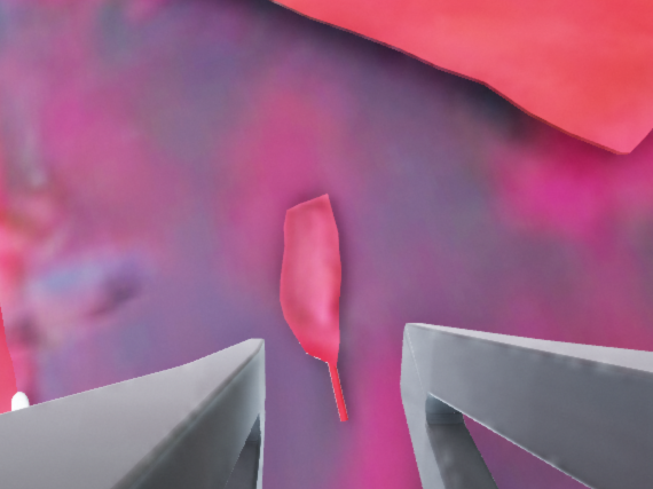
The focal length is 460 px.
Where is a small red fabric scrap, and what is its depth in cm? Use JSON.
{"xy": [309, 294], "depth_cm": 12.3}
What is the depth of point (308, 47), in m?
0.15
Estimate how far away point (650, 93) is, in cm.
12.1
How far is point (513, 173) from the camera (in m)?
0.13
